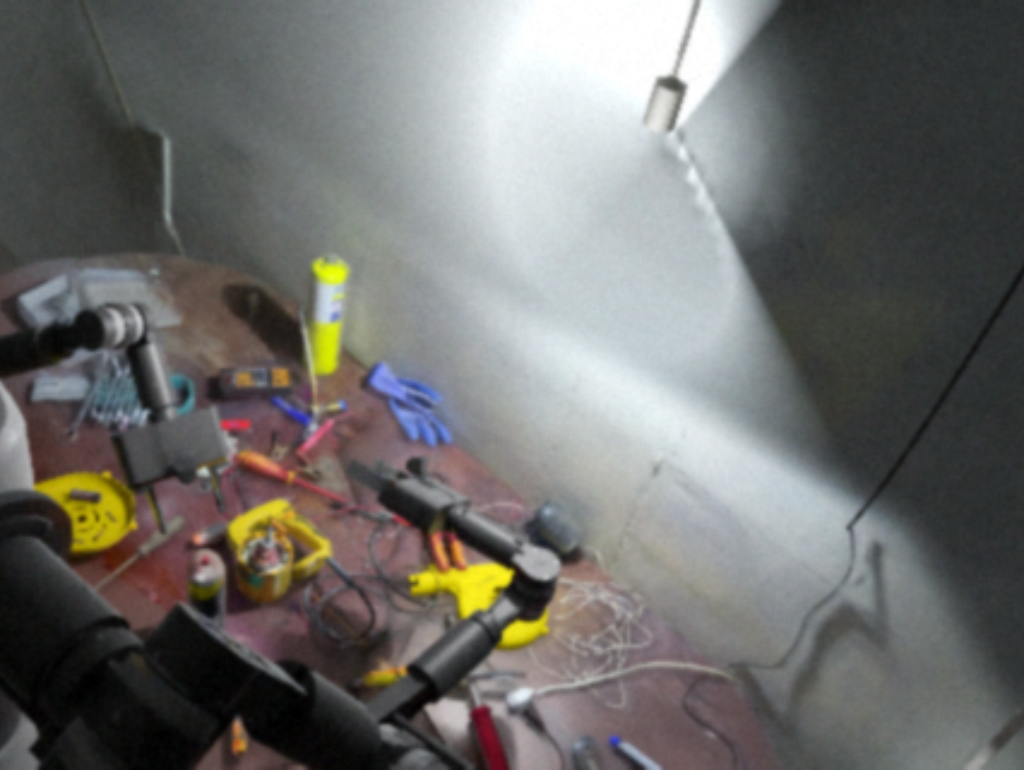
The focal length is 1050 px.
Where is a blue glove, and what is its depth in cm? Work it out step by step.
Location: (414, 419)
Edge pixels: (373, 365), (450, 442)
Span in the image = √((450 - 373)² + (442 - 365)²) = 109 px
True span ≈ 21.4 cm
Depth = focal length × true span / span in the image = 1050 × 21.4 / 109 = 206.1 cm
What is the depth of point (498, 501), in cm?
188.4
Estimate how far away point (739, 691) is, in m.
1.674
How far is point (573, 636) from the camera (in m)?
1.698
